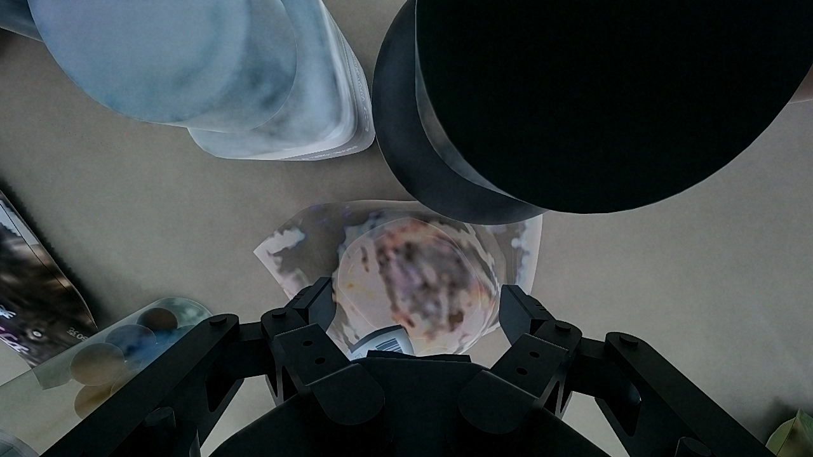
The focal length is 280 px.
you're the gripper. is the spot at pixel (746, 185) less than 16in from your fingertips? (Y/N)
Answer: Y
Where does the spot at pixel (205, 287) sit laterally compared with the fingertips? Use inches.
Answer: 5.4in left
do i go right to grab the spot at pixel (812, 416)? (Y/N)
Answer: Y
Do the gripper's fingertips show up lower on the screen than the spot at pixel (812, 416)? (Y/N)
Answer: N
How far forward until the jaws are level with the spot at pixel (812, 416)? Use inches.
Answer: around 1.3in
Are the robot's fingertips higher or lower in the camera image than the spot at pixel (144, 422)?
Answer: higher
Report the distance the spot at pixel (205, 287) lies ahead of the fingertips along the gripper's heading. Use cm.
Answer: around 2.4cm
